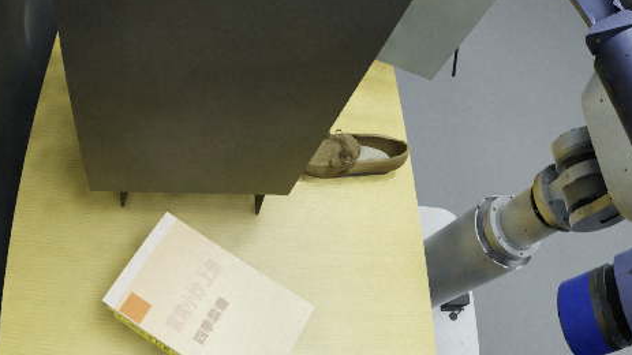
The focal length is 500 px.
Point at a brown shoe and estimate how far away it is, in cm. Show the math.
Position in the image: (351, 153)
Endpoints: (357, 133), (357, 176)
Span in pixels = 176 - 133 = 43 px
True span ~ 8.4 cm
Depth = focal length * true span / span in pixels = 500 * 8.4 / 43 = 97.7 cm
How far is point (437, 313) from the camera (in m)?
1.39
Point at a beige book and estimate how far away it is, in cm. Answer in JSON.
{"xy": [208, 301], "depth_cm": 70.2}
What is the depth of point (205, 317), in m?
0.69
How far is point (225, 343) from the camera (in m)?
0.68
